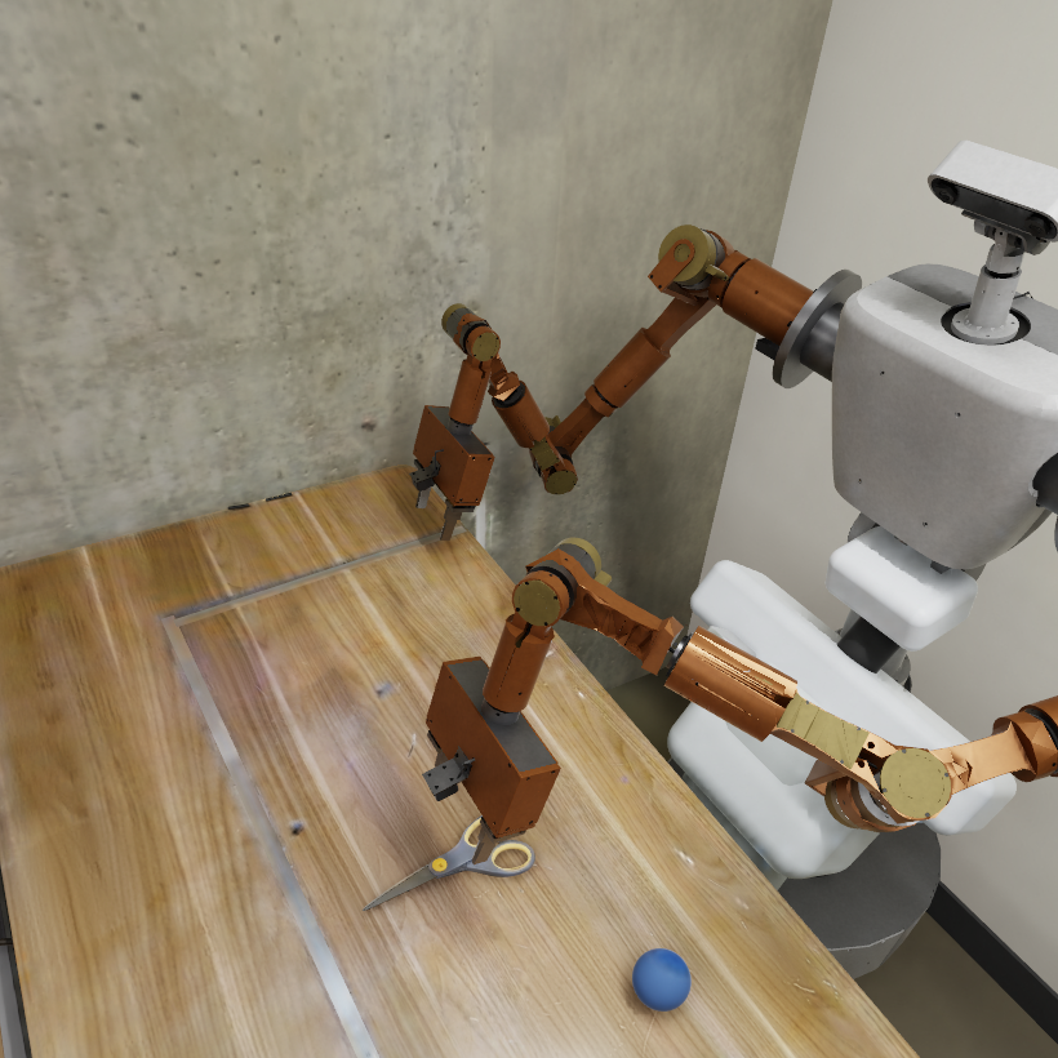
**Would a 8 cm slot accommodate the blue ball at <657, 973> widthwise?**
yes

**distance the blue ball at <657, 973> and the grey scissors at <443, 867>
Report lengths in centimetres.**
~25.8 cm

